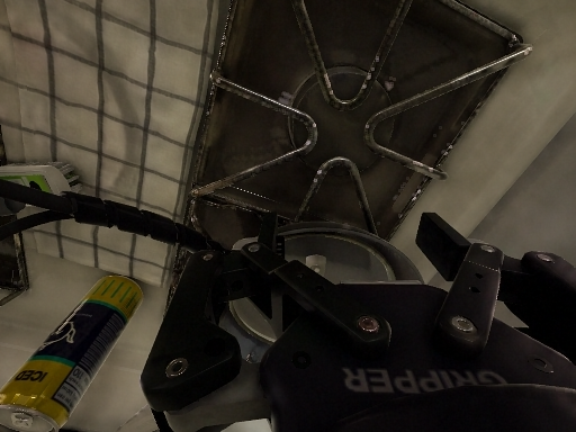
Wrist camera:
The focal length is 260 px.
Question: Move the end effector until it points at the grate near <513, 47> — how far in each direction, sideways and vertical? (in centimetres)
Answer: right 13 cm; up 10 cm

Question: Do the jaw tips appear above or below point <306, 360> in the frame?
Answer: above

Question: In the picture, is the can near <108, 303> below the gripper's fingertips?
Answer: yes

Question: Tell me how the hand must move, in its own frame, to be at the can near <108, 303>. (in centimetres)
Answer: left 23 cm; down 13 cm; forward 6 cm

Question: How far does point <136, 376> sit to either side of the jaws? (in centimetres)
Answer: left 25 cm

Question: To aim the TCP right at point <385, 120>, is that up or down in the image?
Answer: up

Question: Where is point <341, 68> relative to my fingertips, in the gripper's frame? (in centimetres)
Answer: right 1 cm; up 9 cm; forward 10 cm

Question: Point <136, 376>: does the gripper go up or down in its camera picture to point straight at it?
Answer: down

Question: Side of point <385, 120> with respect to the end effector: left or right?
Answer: right

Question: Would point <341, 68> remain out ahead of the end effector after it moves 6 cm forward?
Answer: yes

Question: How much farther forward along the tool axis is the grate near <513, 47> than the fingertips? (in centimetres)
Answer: 8 cm

